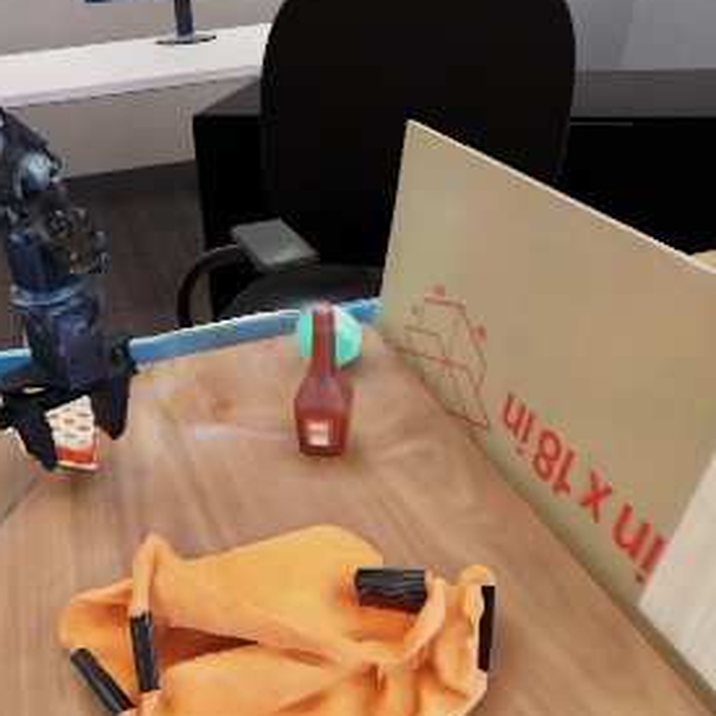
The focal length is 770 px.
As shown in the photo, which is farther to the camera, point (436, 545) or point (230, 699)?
point (436, 545)

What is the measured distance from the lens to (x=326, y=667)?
337 millimetres

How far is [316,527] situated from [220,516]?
6.4 cm

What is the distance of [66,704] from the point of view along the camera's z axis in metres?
0.332

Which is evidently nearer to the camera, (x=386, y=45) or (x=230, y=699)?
(x=230, y=699)

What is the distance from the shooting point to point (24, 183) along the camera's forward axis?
0.369m

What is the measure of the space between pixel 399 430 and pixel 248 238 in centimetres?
57.0

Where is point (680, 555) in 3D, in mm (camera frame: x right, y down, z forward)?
(146, 94, 371)

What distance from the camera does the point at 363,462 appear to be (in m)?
0.514

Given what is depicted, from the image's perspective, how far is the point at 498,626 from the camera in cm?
39.0

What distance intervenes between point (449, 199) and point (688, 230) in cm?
109.4

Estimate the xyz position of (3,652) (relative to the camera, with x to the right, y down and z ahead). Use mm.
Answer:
(-184, 153, 358)

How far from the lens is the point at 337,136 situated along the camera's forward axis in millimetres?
1337

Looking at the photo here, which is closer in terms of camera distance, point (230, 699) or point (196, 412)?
point (230, 699)

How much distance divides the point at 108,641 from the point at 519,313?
30.6 cm

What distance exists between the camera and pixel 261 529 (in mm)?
450

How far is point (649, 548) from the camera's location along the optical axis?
1.285 ft
